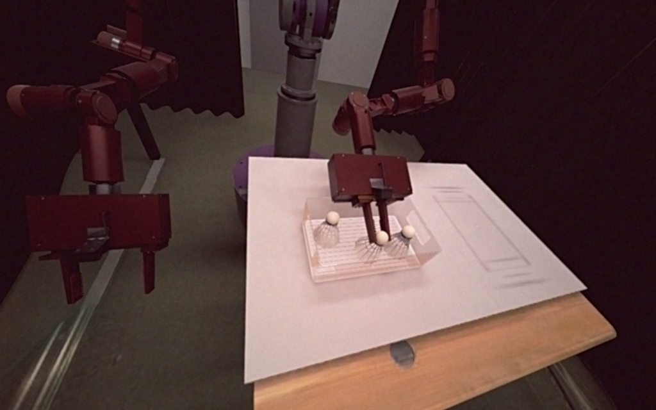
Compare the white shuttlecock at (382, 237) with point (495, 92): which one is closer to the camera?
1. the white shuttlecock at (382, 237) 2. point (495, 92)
1
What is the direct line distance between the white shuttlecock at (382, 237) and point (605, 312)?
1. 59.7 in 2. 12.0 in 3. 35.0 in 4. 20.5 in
1
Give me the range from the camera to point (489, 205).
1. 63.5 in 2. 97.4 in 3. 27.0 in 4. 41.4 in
3
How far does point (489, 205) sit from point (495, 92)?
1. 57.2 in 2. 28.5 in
1
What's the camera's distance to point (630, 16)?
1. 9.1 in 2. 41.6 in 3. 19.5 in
2
